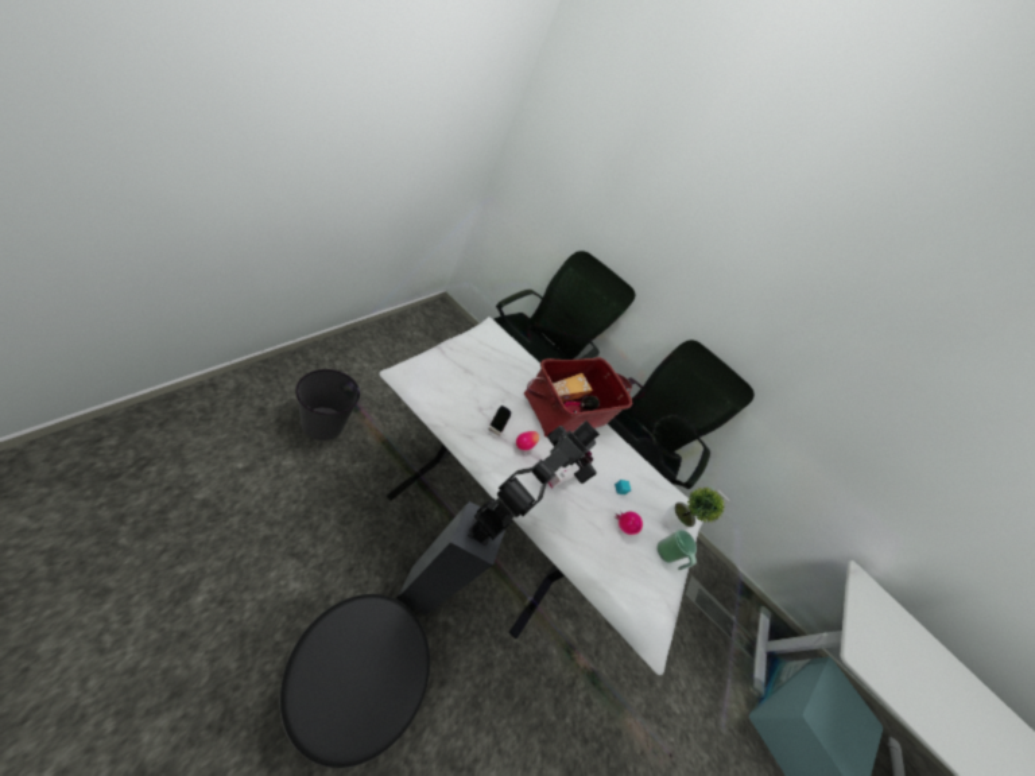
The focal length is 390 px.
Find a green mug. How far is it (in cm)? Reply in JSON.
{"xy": [675, 548], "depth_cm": 131.8}
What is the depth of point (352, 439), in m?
1.92
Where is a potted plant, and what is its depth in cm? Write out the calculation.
Position in the image: (708, 504)
Edges: (664, 525), (721, 497)
Span in pixels = √((721 - 664)² + (525 - 497)²) = 64 px
Real span ≈ 23.7 cm
Distance from the camera = focal length × real span / span in pixels = 390 × 23.7 / 64 = 144.4 cm
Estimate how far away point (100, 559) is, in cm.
128.1
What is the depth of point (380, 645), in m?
1.29
